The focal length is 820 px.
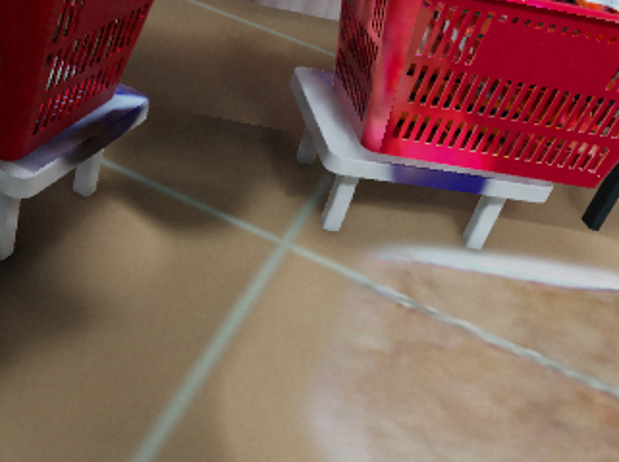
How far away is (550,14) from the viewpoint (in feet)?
2.674

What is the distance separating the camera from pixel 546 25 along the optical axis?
2.702ft

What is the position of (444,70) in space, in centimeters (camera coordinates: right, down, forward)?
(13.5, -16.5, 84.2)

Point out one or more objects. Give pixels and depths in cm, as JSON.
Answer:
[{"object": "stool", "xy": [114, 120], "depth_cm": 80.1}]

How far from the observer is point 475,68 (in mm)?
846

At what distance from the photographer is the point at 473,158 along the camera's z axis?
36.62 inches

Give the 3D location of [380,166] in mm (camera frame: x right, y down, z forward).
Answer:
(76, -73, 913)

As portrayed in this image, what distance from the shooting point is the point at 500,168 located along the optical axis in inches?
37.21

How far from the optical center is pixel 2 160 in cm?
68.8

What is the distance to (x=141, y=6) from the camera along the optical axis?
0.744 metres

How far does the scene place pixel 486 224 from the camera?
1036mm
